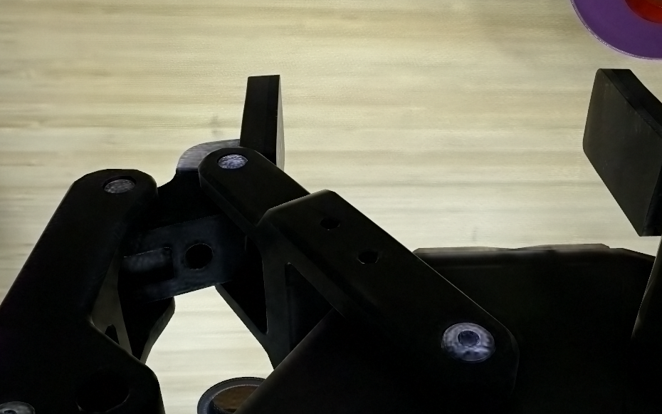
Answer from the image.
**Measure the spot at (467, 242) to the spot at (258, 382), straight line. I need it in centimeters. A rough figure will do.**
Roughly 24 cm in a straight line.

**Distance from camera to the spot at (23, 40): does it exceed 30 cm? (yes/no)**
yes

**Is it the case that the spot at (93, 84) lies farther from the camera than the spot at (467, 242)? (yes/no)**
no

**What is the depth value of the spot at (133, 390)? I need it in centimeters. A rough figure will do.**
The depth is 8 cm.

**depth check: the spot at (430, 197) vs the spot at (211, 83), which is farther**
I think the spot at (430, 197).

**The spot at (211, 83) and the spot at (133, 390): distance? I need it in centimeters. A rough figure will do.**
About 42 cm apart.

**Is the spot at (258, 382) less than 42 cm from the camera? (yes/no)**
no

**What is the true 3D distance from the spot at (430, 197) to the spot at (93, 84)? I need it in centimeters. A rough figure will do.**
About 26 cm apart.

